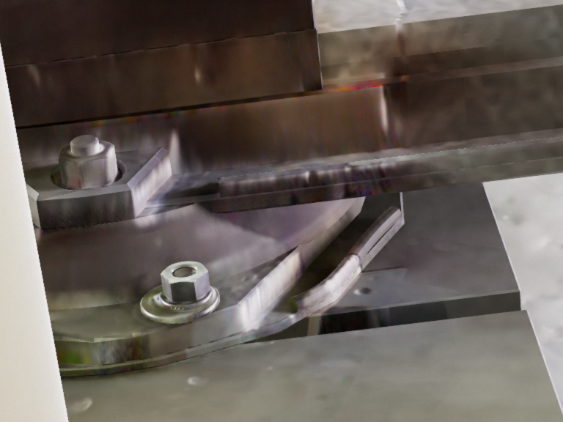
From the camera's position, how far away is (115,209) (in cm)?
102.0

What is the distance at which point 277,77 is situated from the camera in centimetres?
103.7

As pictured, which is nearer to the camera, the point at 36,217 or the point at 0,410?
the point at 0,410

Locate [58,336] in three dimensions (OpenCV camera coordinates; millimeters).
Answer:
(-98, 55, 1001)

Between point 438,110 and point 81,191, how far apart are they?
0.170 meters

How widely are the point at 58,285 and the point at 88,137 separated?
0.223ft

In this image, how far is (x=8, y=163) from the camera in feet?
1.349

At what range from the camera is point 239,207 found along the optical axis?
3.395ft

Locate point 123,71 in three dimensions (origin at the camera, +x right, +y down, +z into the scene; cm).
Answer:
(-7.1, -6.3, 103.0)

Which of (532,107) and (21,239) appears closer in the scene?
(21,239)

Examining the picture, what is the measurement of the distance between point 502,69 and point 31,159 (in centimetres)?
22.0

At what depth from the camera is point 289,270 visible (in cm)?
104.6

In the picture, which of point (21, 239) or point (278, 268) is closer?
point (21, 239)

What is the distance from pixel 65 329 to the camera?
3.299 ft

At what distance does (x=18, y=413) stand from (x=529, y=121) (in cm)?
67.0

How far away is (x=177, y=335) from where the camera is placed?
3.287ft

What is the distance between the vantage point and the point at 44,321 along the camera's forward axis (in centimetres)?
43.7

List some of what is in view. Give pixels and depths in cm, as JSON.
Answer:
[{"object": "silver nut", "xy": [183, 285], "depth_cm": 99.8}, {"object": "small steel washer", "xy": [171, 305], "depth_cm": 100.2}]
